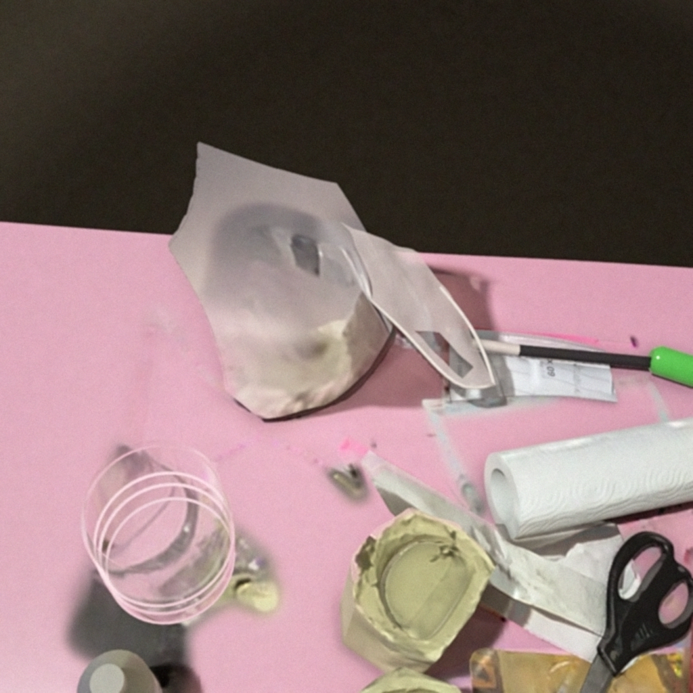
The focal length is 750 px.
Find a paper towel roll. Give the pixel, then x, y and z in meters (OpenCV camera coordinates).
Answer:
(534, 491), at (0.135, 0.104, 0.536)

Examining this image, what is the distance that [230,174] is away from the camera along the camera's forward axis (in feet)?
2.183

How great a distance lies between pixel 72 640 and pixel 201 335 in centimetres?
25.6

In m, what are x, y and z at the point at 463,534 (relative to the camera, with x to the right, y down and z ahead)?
(0.075, 0.121, 0.480)

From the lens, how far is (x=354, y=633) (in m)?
0.490

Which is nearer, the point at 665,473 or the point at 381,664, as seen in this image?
the point at 381,664

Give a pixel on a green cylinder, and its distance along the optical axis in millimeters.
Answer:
(677, 362), 655 millimeters

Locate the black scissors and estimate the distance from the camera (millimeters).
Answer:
[618, 643], 533 millimeters

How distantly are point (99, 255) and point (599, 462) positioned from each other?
1.500 ft

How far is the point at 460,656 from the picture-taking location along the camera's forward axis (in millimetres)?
530

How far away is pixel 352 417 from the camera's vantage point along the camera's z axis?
61.8 cm

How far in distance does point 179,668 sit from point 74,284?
1.094ft

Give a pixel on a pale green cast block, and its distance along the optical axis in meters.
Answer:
(409, 606), 0.466 meters

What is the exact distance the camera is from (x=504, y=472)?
0.552 m

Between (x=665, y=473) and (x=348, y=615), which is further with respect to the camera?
(x=665, y=473)

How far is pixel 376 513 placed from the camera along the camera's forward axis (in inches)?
22.72

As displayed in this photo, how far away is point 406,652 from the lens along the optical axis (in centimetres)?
44.3

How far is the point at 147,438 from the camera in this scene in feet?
1.926

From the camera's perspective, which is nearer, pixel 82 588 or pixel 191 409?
pixel 82 588

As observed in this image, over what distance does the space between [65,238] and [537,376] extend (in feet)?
1.444

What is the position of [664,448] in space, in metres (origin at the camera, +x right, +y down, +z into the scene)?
(0.240, 0.077, 0.565)
